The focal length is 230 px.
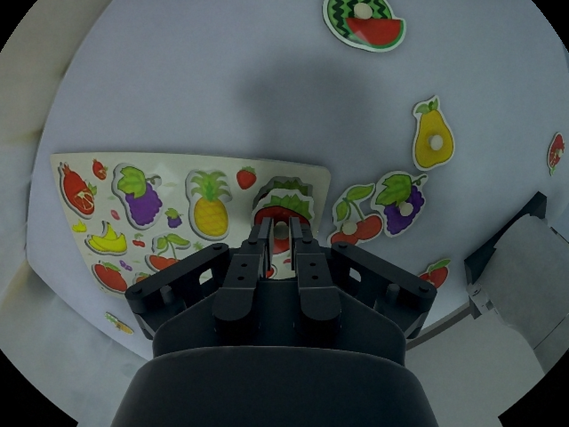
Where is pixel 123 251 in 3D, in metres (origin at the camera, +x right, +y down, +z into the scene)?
(-0.187, 0.044, 0.212)

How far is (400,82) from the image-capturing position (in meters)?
0.134

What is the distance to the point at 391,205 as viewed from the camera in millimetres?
183

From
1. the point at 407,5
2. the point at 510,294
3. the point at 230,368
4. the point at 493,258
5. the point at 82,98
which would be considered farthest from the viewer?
the point at 493,258

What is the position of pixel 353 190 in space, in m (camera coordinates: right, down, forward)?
(0.056, -0.018, 0.177)

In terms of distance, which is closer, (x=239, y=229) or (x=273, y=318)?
(x=273, y=318)

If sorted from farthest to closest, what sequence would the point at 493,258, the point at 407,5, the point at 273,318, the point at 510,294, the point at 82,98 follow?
1. the point at 493,258
2. the point at 510,294
3. the point at 82,98
4. the point at 407,5
5. the point at 273,318

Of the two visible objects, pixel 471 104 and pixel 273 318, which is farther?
pixel 471 104

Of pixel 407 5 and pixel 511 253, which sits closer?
pixel 407 5

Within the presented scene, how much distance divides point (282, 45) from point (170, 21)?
0.089 metres

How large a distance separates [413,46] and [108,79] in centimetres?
24.7

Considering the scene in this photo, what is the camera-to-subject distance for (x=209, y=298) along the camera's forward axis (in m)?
0.076

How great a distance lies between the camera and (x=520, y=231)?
17.1 cm

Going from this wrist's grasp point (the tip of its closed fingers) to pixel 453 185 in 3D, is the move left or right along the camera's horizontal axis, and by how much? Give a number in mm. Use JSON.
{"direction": "right", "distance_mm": 169}

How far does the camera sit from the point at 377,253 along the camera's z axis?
21.7cm

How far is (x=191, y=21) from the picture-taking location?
0.110 meters

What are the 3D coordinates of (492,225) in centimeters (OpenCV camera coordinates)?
(26.8, 1.5, 20.3)

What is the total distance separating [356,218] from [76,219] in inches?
12.15

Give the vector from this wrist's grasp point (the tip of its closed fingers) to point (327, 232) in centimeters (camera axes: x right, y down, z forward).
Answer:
(4.2, 0.3, 4.5)

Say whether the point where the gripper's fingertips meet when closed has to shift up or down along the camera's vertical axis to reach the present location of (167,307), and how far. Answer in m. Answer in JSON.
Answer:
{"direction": "down", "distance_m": 0.024}

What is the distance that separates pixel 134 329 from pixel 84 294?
116mm

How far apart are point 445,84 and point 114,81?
10.81 inches

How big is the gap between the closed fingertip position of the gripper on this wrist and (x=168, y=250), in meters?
0.130

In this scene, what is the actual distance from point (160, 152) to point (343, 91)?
146mm

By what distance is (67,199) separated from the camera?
6.88 inches

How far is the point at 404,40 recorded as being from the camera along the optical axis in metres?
0.117

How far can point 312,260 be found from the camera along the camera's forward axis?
9.1cm
